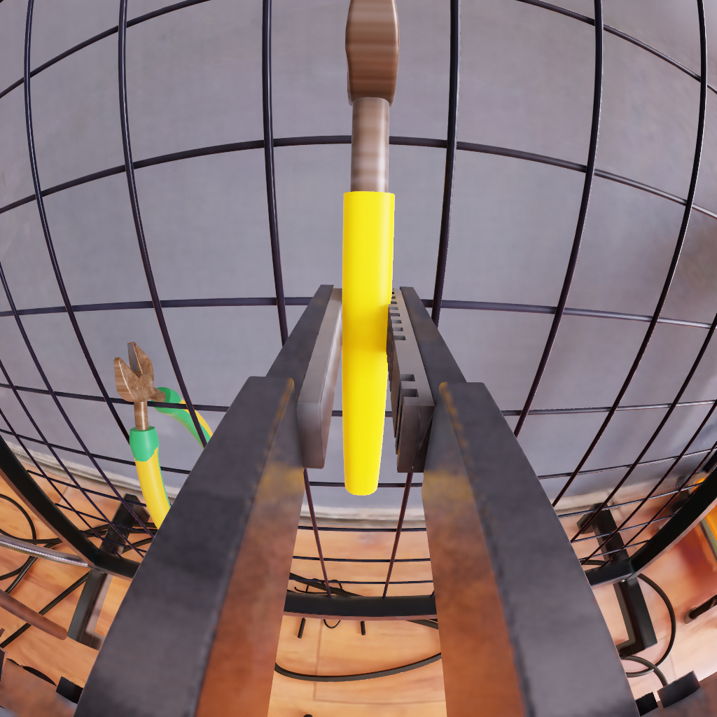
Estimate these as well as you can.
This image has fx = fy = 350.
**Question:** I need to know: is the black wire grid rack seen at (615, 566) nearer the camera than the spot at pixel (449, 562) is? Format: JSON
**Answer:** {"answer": false}

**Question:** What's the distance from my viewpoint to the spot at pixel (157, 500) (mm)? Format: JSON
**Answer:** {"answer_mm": 194}

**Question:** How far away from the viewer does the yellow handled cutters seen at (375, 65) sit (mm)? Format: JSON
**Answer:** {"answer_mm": 55}

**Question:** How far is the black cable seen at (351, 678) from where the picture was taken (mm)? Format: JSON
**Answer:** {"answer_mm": 353}

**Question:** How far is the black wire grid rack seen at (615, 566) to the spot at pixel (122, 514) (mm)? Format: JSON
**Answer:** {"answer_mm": 827}

